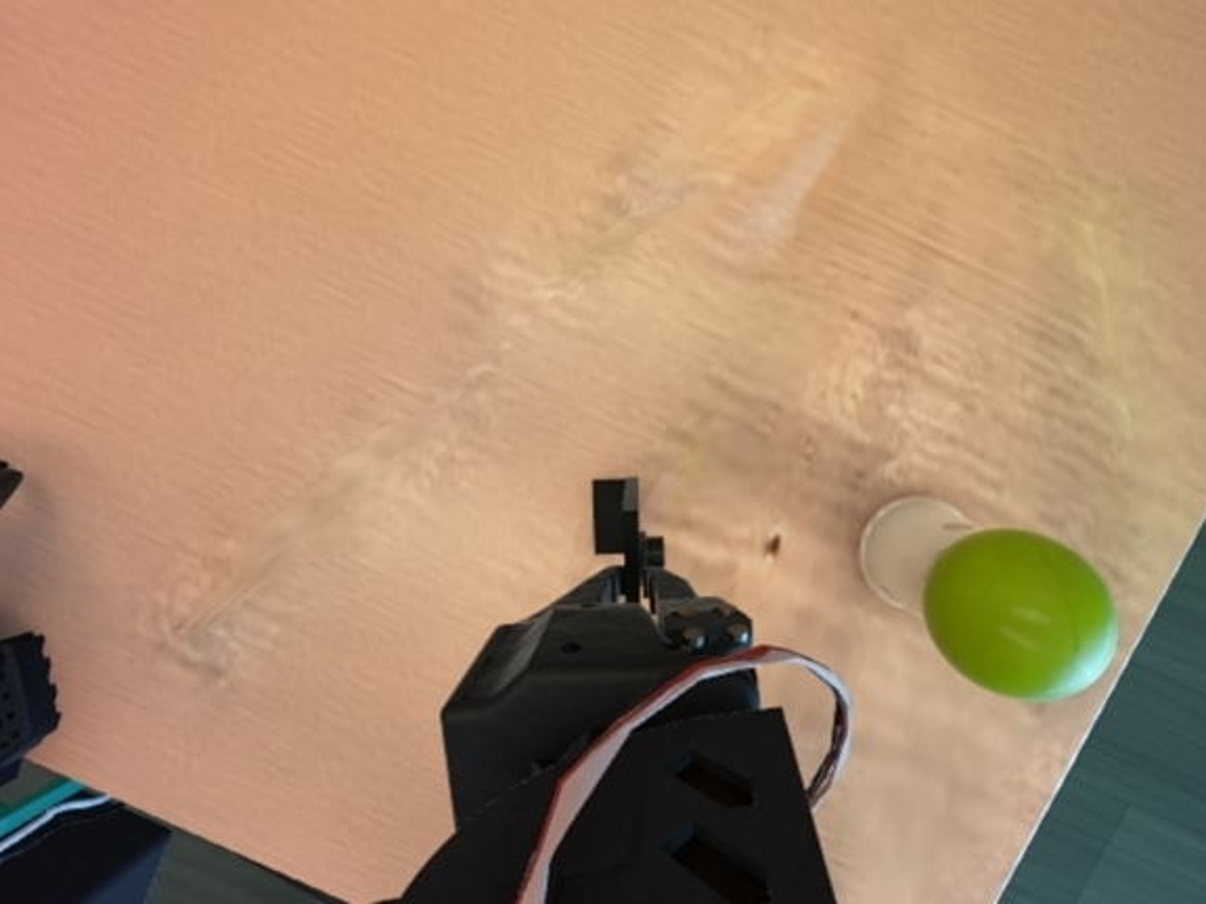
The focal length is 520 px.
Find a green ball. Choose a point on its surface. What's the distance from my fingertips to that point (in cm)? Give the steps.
Where the fingertips would meet: at (661, 573), depth: about 20.3 cm
Green ball: at (1041, 641), depth: about 16.8 cm
Forward = object depth - fingertip depth = 16.8 - 20.3 = -3.5 cm
Right of the fingertips: about 12.4 cm
Down from the fingertips: about 1.5 cm
Distance = sqrt(forward^2 + right^2 + down^2) = sqrt((-3.5)^2 + 12.4^2 + 1.5^2) = 13.0 cm
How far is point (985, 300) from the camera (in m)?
0.273
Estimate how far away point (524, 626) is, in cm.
13.2
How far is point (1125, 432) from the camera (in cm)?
27.6
